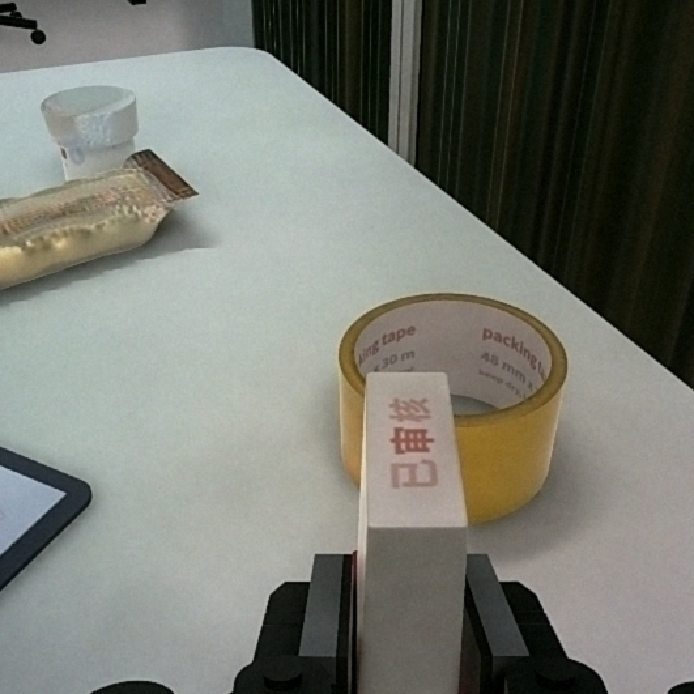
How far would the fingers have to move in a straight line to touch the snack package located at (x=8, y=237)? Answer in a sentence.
The fingertips are 14.5 in from the snack package located at (x=8, y=237).

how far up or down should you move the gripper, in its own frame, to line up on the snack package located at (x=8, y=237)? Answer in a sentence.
The gripper's vertical error to the snack package located at (x=8, y=237), expressed in its own frame, is 2.2 in up.

